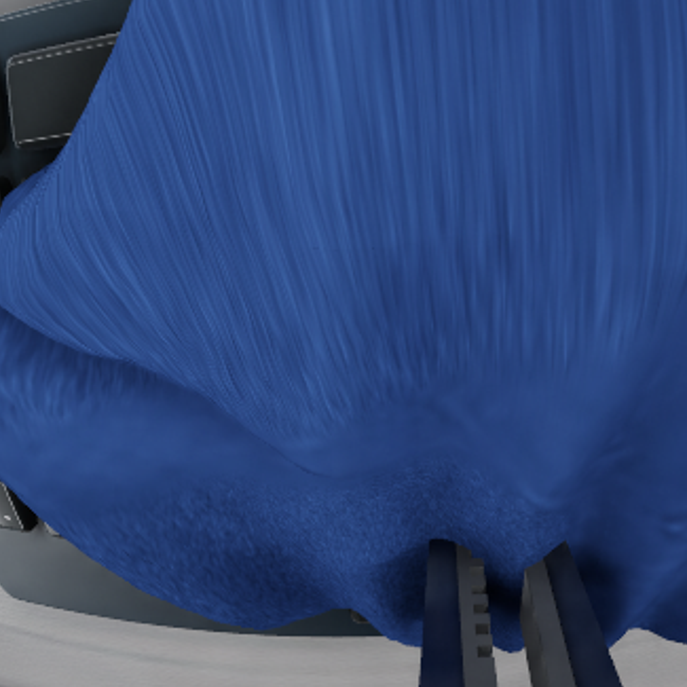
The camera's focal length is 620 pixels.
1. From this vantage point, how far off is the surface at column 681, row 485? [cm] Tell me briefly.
Roughly 7.9 centimetres.
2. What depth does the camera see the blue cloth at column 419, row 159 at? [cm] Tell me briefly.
Roughly 6.3 centimetres from the viewpoint.
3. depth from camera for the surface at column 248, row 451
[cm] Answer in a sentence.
It's 8.8 centimetres away.
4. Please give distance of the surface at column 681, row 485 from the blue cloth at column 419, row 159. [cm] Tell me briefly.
roughly 6.0 centimetres
